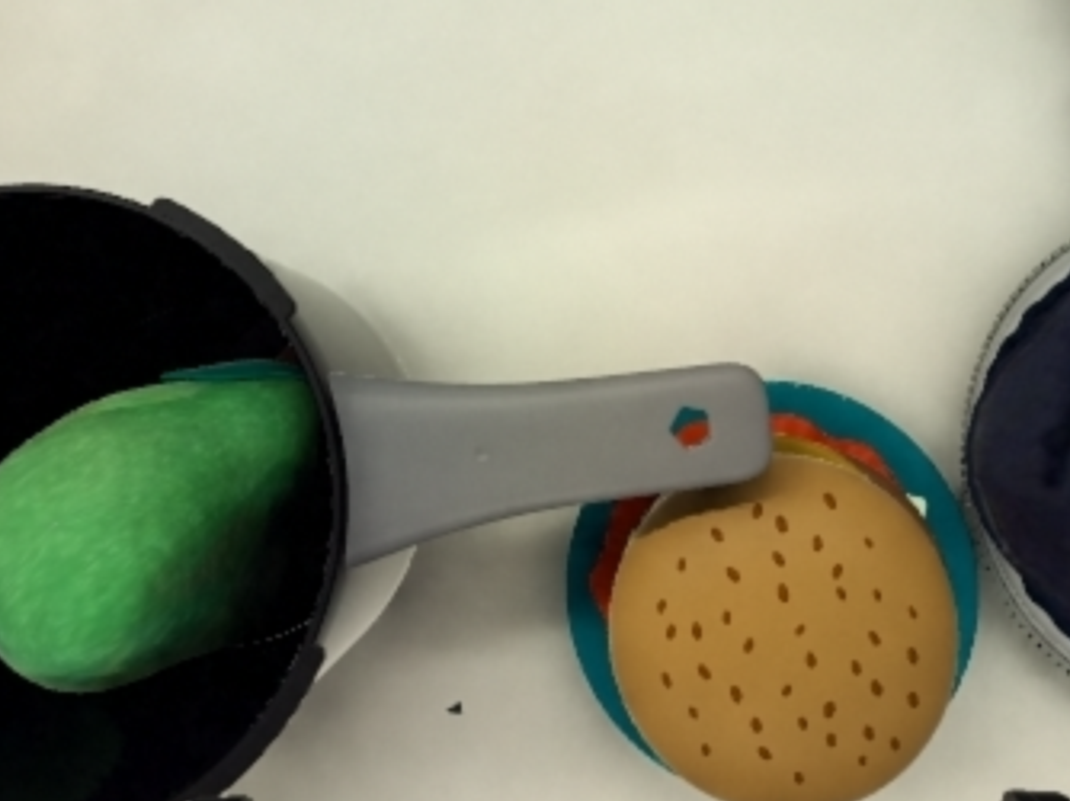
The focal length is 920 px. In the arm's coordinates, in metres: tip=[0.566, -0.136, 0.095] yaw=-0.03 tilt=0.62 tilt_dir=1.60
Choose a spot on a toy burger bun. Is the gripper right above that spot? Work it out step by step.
Toy burger bun: pixel (776, 703)
Where the gripper would land: (646, 622)
Error right in the image ≈ 0.023 m
Error up in the image ≈ -0.012 m
Image right, in the arm's axes = (cos(yaw), sin(yaw)) = (cos(-0.03), sin(-0.03)) = (1.000, -0.030)
Image up, in the arm's axes = (-sin(yaw), cos(yaw)) = (0.030, 1.000)
Move = error right × image right + error up × image up = 0.023 × (1.000, -0.030) + (-0.012) × (0.030, 1.000) = (0.023, -0.013) m
Goal = tip + move = (0.566, -0.136) + (0.023, -0.013) = (0.589, -0.149) m
Length of the move = √(0.023² + (-0.013)²) = 0.026 m
Lined up (within 0.02 m)? 0.026 ≥ 0.02, so no
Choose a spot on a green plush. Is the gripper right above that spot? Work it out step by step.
Green plush: pixel (139, 498)
Where the gripper would land: (646, 622)
Error right in the image ≈ -0.100 m
Error up in the image ≈ 0.022 m
Image right, in the arm's axes = (cos(yaw), sin(yaw)) = (cos(-0.03), sin(-0.03)) = (1.000, -0.030)
Image up, in the arm's axes = (-sin(yaw), cos(yaw)) = (0.030, 1.000)
Move = error right × image right + error up × image up = -0.100 × (1.000, -0.030) + 0.022 × (0.030, 1.000) = (-0.099, 0.025) m
Goal = tip + move = (0.566, -0.136) + (-0.099, 0.025) = (0.467, -0.111) m
Length of the move = √((-0.099)² + 0.025²) = 0.102 m
Lined up (within 0.02 m)? 0.102 ≥ 0.02, so no
